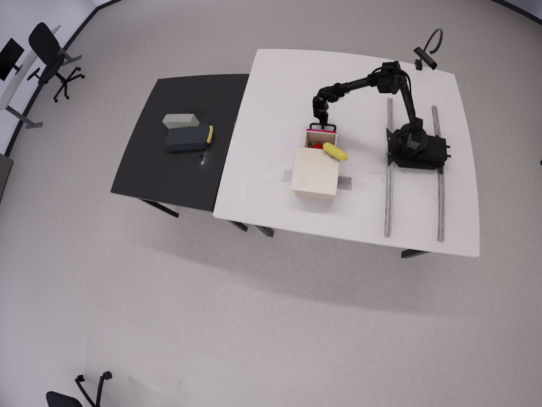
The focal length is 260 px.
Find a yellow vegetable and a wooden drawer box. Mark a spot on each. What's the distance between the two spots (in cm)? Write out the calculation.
Yellow vegetable: pixel (338, 153), depth: about 79.3 cm
Wooden drawer box: pixel (309, 164), depth: about 83.3 cm
Difference across the image: about 9.4 cm
Depth difference = 83.3 - 79.3 = 4.0 cm
Straight-line distance = sqrt(difference across the image^2 + depth difference^2) = sqrt(9.4^2 + 4.0^2) = 10.2 cm
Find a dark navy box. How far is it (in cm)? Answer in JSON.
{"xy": [173, 142], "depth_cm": 109.6}
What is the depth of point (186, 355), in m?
1.486
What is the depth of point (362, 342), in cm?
134.2
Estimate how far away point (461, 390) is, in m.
1.080
